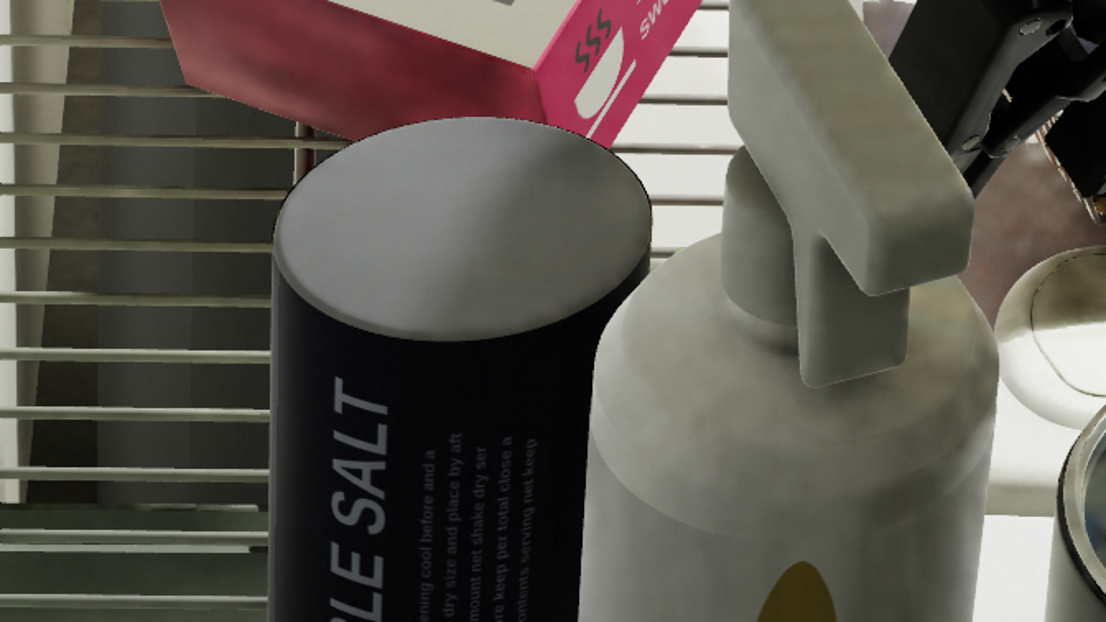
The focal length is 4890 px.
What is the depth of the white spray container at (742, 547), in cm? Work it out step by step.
Real span ≈ 7.8 cm
Edge pixels: (582, 538), (979, 562)
Apparent span = √((979 − 582)² + (562 − 538)²) = 398 px
Distance from the camera = focal length × real span / apparent span = 4890 × 7.8 / 398 = 95.8 cm
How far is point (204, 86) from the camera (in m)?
1.357
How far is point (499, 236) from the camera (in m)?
1.076
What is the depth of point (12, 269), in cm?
298.2
